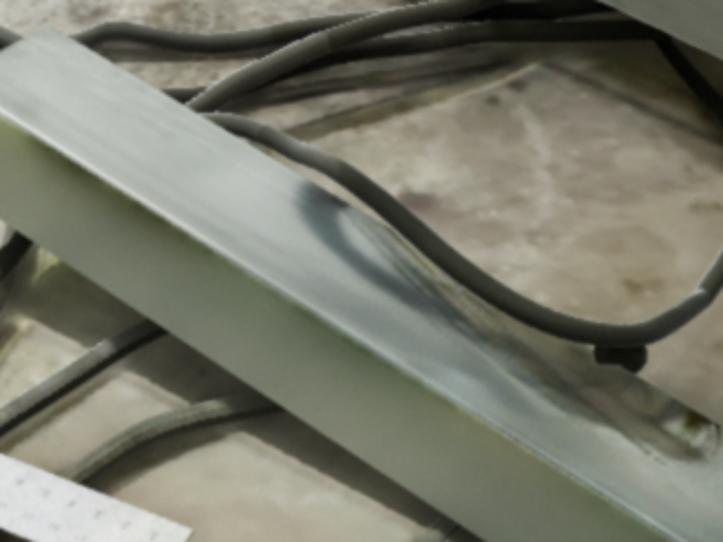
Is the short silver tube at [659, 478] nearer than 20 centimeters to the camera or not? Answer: Nope
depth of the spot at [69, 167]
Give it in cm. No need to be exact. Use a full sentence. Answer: In camera coordinates, the spot at [69, 167] has a depth of 54 centimeters.
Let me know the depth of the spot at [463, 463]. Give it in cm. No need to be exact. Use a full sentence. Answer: The camera is separated from the spot at [463, 463] by 49 centimeters.
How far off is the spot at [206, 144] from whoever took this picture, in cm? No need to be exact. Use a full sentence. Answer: The camera's distance to the spot at [206, 144] comes out to 55 centimeters.
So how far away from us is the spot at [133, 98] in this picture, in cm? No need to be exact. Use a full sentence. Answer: The range from the camera to the spot at [133, 98] is 56 centimeters.
